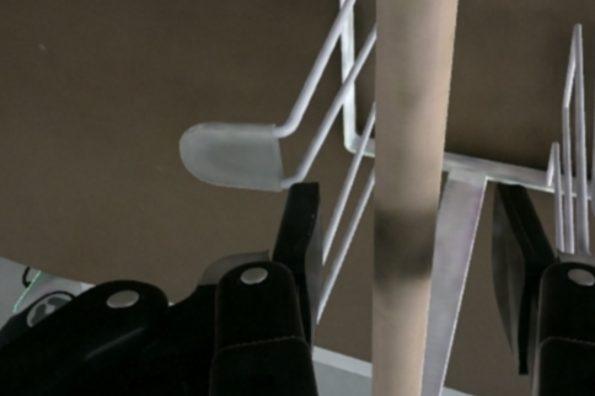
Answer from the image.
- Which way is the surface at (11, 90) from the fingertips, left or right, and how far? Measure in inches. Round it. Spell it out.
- nine inches left
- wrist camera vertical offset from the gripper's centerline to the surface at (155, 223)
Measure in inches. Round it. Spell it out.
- five inches down
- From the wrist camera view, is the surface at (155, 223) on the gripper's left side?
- yep
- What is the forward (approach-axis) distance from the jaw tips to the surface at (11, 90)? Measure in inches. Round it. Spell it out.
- ten inches
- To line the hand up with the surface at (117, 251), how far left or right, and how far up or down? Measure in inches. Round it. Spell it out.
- eight inches left and seven inches down
